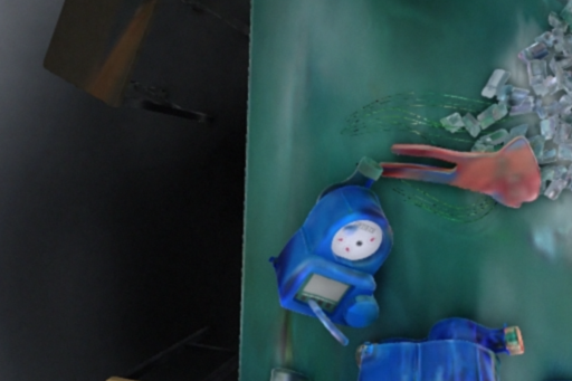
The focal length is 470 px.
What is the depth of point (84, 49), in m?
1.10
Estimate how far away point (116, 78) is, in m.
1.08
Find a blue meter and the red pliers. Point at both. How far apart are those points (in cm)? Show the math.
Blue meter: at (334, 251), depth ≈ 53.2 cm
Red pliers: at (517, 159), depth ≈ 52.4 cm
Difference across the image ≈ 23.0 cm
Depth difference = 53.2 − 52.4 = 0.8 cm
Distance = √(difference across the image² + depth difference²) = √(23.0² + 0.8²) = 23.0 cm
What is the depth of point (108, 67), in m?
1.08
